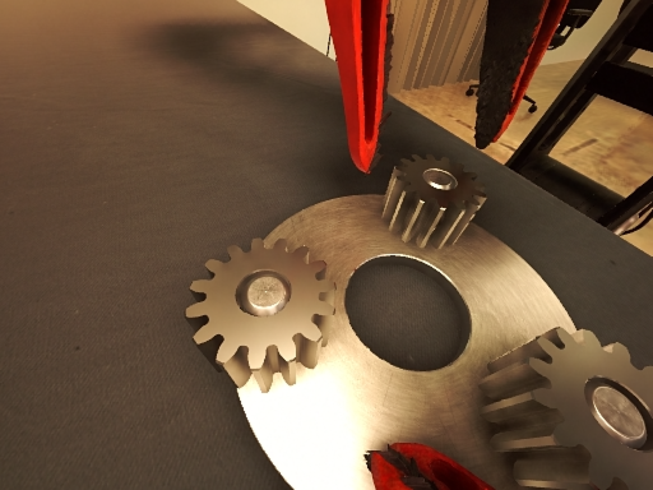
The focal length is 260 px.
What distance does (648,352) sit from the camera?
11.1 centimetres

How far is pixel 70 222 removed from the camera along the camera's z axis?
12.9 cm

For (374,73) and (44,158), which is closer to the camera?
(374,73)

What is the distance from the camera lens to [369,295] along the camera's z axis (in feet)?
0.38

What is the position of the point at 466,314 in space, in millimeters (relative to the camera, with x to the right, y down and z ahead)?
(57, 29, 108)

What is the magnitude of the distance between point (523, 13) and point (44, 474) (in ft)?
0.72

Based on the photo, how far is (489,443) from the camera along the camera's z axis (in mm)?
79

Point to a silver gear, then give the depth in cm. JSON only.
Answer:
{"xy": [407, 207], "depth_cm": 12.0}

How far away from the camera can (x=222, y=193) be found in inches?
5.97

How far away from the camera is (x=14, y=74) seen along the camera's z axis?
0.23 meters

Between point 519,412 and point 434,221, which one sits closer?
point 519,412

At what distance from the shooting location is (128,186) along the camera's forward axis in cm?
14.8

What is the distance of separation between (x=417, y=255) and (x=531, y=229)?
8.5 cm

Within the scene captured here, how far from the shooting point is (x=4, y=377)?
8.6 centimetres

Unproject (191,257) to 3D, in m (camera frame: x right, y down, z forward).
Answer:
(-0.062, 0.006, 0.122)

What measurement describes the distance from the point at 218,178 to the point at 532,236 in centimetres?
18.7

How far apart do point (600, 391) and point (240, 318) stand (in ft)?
0.31

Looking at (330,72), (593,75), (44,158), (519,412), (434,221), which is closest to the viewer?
(519,412)
